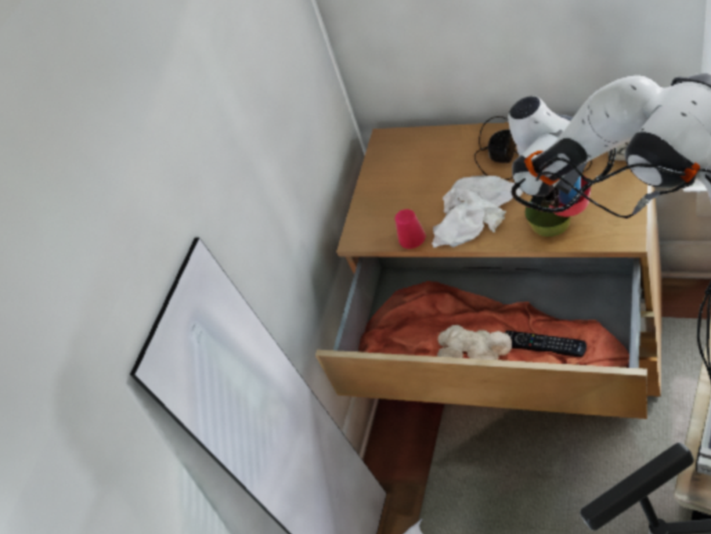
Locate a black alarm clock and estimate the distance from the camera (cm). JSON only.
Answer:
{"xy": [498, 144], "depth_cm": 235.0}

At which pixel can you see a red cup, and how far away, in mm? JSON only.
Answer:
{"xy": [404, 223], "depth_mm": 2202}

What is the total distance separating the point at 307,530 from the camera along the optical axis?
7.203 feet

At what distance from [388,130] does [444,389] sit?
84.2cm

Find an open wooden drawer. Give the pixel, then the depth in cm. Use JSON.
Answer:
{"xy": [415, 379], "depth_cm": 216.2}

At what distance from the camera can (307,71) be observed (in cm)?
231.2

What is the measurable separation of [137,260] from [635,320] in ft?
3.820

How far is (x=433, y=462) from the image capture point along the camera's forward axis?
267.2 cm

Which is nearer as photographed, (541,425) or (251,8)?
(251,8)

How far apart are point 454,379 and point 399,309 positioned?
14.33 inches

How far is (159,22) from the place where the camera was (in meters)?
1.654

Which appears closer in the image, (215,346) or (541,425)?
(215,346)

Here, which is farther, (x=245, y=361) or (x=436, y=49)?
(x=436, y=49)

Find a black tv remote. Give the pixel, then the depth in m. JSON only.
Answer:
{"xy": [524, 338], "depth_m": 2.214}

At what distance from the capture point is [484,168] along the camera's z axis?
7.775 feet

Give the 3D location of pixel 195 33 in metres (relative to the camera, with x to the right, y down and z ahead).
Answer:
(-0.333, -0.486, 1.777)

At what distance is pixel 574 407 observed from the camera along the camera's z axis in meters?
2.090

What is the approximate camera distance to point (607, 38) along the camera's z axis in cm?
220.6

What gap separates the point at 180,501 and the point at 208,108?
83.4 cm

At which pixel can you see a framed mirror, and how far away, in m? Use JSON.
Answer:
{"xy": [266, 430], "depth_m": 2.023}

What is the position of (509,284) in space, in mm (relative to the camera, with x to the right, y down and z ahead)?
(431, 48, 2380)

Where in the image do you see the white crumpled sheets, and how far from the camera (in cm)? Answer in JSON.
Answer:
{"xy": [480, 188], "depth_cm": 231.7}

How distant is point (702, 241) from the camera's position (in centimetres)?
273.2
